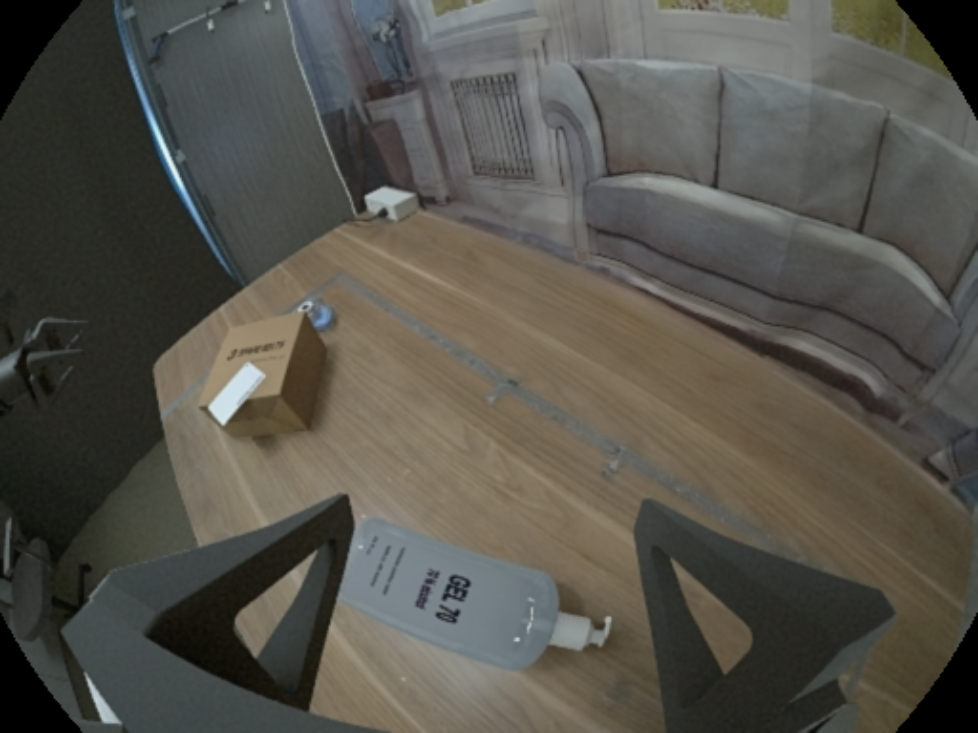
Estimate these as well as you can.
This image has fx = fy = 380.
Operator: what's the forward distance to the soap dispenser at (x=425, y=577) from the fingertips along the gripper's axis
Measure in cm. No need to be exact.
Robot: 11 cm.
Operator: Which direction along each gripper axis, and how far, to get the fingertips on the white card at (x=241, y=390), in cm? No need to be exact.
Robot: Left 33 cm / down 9 cm / forward 28 cm.
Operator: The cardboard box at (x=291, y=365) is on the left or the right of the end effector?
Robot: Left.
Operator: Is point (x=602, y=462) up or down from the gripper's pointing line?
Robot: Down.
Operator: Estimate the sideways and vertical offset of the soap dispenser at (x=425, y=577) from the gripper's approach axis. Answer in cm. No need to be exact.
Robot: Left 6 cm / down 18 cm.
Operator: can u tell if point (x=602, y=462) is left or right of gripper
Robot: Right.
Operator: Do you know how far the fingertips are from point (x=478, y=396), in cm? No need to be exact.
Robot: 37 cm.
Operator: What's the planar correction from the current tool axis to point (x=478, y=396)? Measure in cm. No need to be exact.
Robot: Left 3 cm / down 12 cm.
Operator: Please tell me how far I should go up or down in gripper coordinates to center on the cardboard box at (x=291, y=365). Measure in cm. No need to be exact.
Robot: Down 7 cm.
